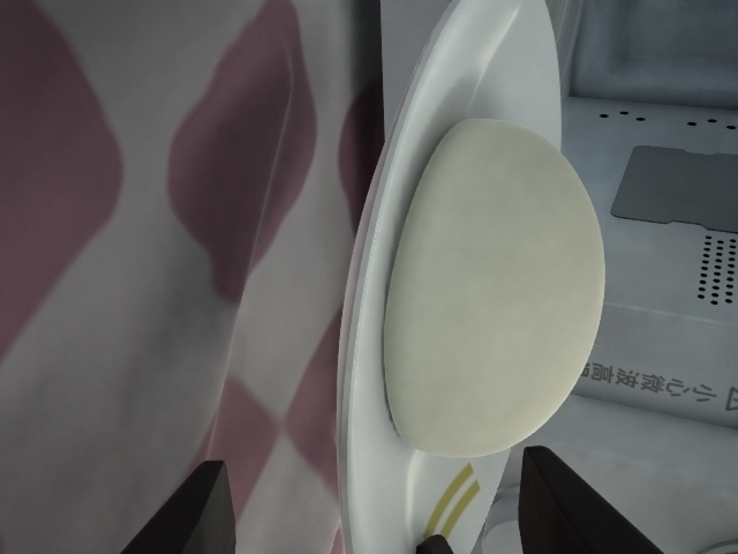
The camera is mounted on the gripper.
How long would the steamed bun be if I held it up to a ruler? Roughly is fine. 8 cm
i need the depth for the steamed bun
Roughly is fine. 17 cm
